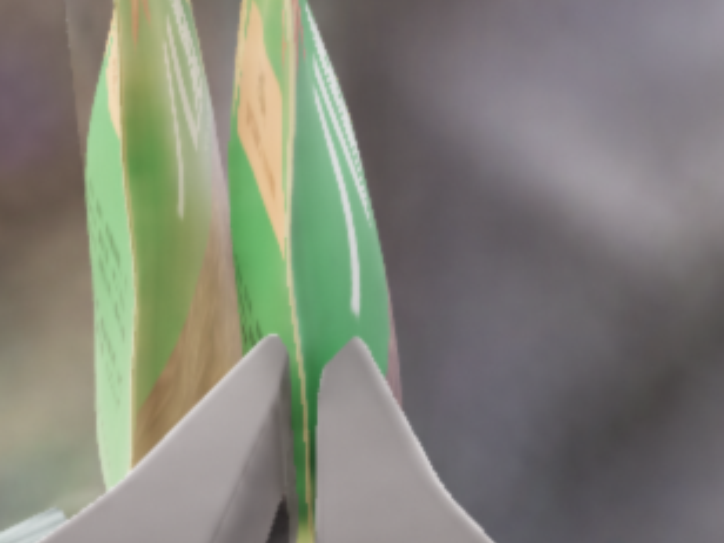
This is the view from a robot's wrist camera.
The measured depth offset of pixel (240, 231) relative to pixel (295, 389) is 1.0 inches.
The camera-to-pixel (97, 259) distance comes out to 5.2 inches.
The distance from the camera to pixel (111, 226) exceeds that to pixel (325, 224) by 1.7 inches.
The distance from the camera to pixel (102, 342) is 5.2 inches.
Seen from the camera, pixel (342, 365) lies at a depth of 3.1 inches.
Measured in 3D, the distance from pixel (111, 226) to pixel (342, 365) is 2.1 inches.
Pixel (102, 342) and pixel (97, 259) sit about 0.5 inches from each other.
